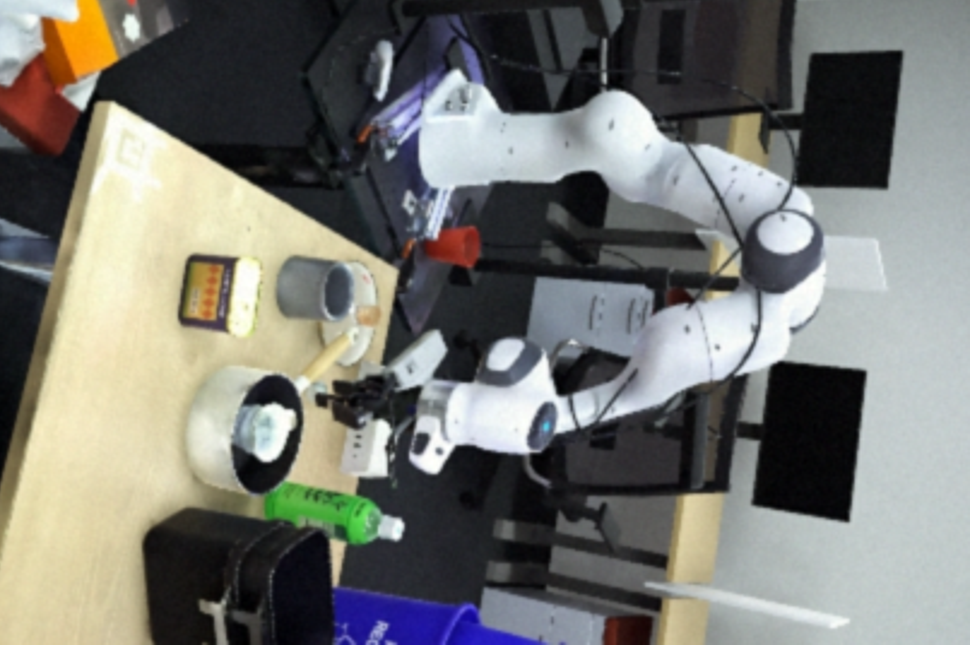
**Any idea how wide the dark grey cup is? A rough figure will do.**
0.1 m, roughly.

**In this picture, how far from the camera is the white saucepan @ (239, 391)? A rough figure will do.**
Its depth is about 1.3 m.

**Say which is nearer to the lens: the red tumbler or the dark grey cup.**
I'd say the dark grey cup.

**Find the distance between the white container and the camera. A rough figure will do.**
It's 1.4 m away.

